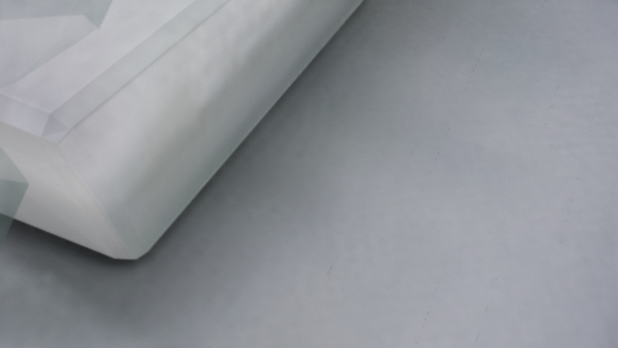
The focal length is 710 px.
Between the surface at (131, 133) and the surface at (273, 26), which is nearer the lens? The surface at (131, 133)
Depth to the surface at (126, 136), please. Approximately 4.9 in
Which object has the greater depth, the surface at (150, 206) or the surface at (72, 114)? The surface at (150, 206)
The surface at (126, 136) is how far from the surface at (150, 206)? Approximately 0.9 in
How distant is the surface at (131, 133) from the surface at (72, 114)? Approximately 0.6 in
